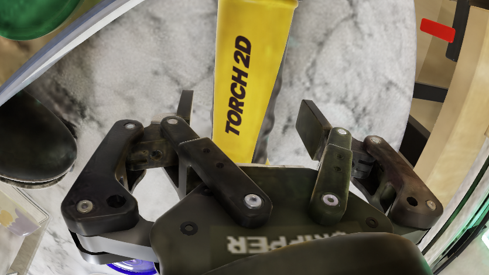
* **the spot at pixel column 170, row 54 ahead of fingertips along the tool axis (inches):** 1.3
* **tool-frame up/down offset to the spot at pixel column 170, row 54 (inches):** 0.9 up
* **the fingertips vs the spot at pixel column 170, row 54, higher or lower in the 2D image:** lower
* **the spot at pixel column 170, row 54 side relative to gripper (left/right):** left
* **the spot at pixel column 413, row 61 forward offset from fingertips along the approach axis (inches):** 1.4
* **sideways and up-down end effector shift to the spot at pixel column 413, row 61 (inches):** 6.4 right; 1.1 up
